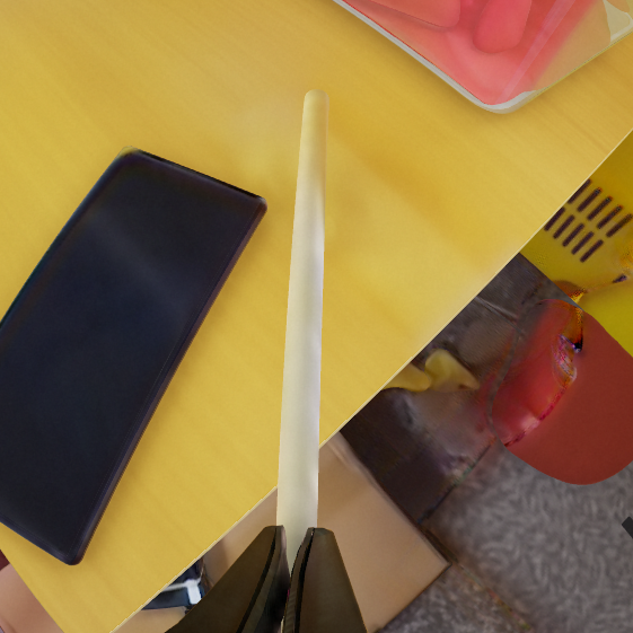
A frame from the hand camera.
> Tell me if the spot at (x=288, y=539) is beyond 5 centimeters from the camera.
Yes.
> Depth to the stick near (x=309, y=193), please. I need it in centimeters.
13.0 centimeters.
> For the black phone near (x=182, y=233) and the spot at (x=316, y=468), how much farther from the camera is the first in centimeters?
11.8 centimeters.
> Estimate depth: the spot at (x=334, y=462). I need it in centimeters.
55.5 centimeters.
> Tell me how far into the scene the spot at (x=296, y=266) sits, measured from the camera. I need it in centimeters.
12.0 centimeters.
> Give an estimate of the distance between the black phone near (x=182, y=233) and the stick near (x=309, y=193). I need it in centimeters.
10.2 centimeters.
